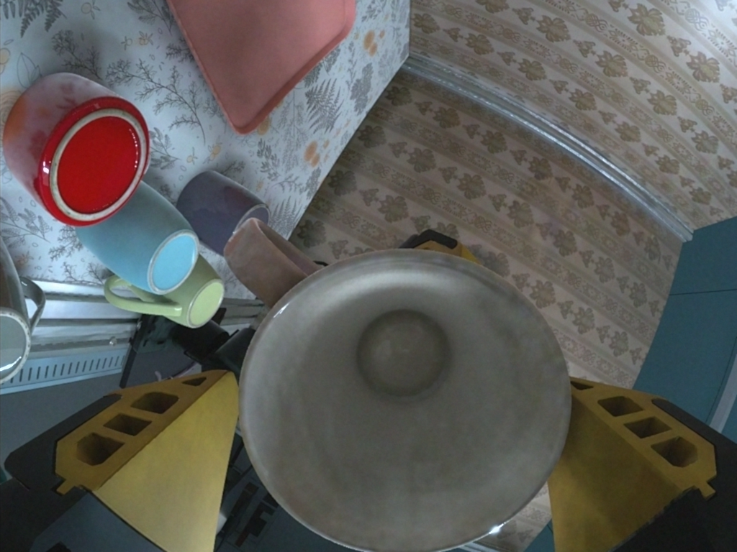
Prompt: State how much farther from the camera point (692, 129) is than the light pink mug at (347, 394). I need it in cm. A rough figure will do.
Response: 28cm.

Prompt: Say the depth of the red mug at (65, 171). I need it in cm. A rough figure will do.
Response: 13cm.

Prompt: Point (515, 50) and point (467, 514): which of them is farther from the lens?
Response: Point (515, 50).

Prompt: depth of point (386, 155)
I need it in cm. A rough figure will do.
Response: 78cm.

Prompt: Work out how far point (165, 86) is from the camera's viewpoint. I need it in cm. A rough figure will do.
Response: 24cm.

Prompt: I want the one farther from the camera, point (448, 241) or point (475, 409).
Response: Point (448, 241).

